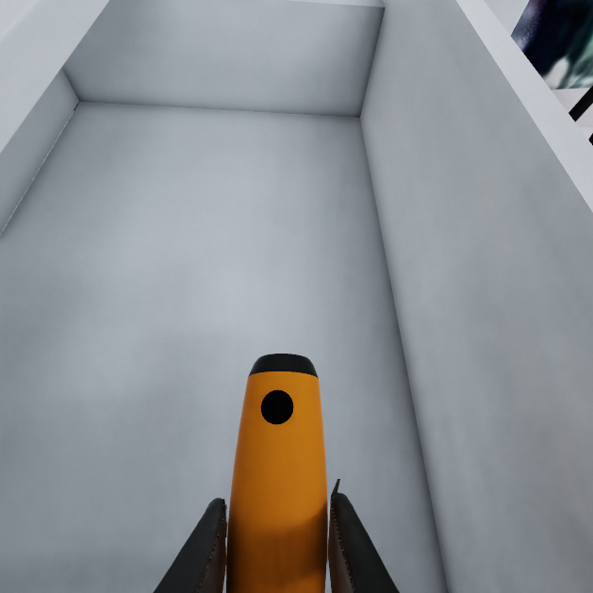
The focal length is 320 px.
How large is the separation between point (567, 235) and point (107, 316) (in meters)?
0.235

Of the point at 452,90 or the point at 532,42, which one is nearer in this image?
the point at 452,90

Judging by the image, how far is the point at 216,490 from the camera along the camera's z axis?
163 millimetres

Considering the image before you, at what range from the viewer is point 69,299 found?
212mm

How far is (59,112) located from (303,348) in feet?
1.037

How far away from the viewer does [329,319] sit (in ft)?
0.707

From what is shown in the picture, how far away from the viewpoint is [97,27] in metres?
0.269

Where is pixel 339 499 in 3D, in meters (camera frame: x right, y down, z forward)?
(0.011, 0.052, 0.081)

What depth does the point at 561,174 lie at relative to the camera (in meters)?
0.092

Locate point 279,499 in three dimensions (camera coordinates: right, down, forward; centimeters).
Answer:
(-0.4, 4.8, 7.4)

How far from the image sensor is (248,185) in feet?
0.904

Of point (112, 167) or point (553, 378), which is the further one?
point (112, 167)

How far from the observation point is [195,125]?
31.3cm

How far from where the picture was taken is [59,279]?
219 mm

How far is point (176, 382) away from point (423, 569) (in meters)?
0.160

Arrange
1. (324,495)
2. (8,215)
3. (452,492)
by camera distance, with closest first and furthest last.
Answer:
(324,495)
(452,492)
(8,215)

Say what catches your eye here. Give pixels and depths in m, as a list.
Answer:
- orange handled screwdriver (288,447): 0.079 m

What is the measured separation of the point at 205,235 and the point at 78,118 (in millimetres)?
199
